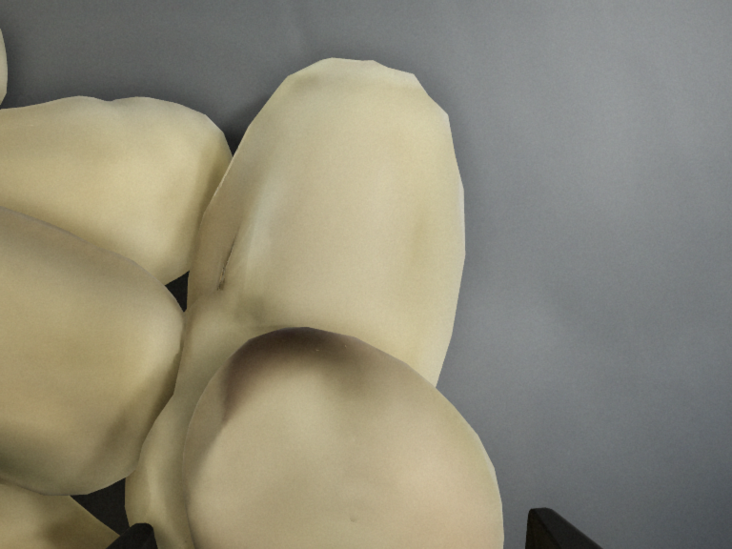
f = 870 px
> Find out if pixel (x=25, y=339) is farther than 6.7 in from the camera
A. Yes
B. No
B
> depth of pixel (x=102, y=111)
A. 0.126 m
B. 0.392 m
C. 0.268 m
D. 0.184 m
A
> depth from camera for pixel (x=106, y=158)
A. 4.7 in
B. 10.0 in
A
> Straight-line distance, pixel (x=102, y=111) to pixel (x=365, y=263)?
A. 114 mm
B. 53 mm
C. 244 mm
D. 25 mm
B
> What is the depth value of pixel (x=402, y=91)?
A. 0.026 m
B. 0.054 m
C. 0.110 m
C
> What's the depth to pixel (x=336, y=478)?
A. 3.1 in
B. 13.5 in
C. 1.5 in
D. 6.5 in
A
